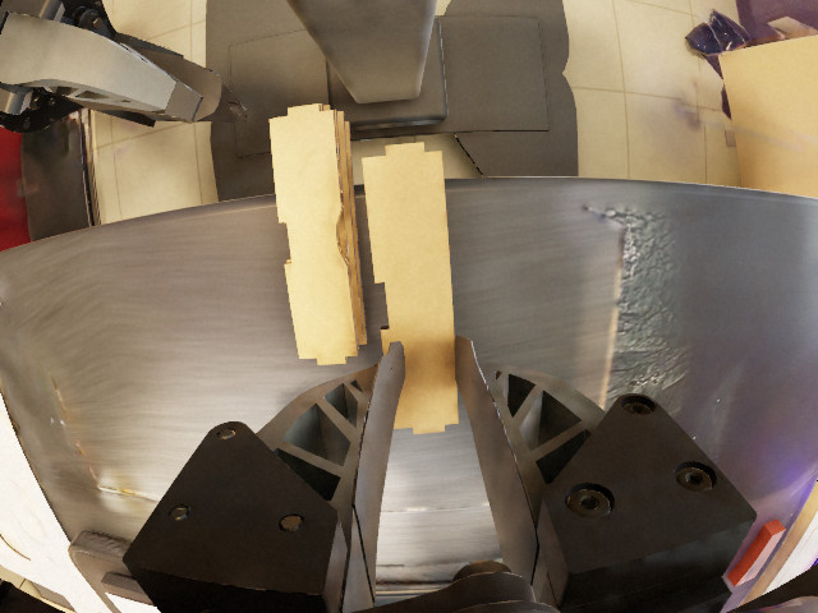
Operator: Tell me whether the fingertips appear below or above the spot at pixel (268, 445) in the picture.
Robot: In the picture, the fingertips are above the spot at pixel (268, 445).
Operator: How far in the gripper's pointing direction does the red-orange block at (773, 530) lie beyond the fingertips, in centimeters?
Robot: 2.8 cm ahead.
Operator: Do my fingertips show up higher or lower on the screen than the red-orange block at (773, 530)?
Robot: The fingertips are higher in the frame.
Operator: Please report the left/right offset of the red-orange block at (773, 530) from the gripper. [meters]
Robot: Probably 0.302 m to the right.
